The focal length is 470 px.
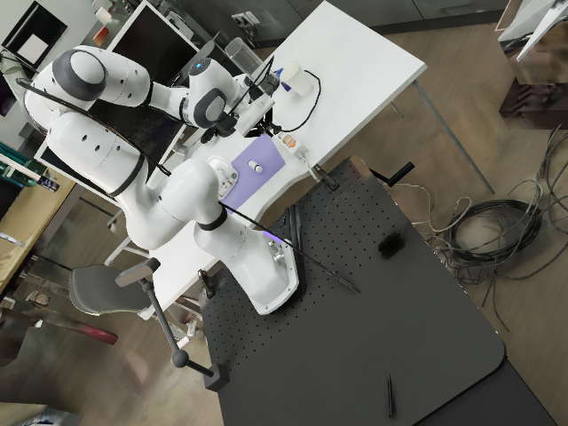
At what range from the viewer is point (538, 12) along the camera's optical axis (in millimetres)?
1358

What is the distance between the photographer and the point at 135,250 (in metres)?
2.259

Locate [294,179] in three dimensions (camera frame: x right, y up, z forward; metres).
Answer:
(0.033, 0.109, 1.546)

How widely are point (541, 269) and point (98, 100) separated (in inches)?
67.57

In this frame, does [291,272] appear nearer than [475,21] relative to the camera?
Yes

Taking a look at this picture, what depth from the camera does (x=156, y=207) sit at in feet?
3.426

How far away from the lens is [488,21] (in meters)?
2.356

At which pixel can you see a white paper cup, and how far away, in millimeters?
(295, 77), 1660 millimeters

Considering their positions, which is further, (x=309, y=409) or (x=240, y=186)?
(x=240, y=186)

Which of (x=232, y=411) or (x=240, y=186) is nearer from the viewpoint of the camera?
(x=232, y=411)

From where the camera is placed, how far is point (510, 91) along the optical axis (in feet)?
6.322

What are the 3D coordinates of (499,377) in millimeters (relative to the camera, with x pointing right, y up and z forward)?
(382, -292, 838)

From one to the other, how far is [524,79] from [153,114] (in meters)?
1.447

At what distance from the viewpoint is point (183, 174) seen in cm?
103.2

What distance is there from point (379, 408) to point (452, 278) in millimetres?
301

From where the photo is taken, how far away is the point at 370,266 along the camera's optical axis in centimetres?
111.8

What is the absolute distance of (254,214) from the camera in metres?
1.579

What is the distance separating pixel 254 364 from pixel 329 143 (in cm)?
71.7

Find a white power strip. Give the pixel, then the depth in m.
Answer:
(301,152), 1.547 m
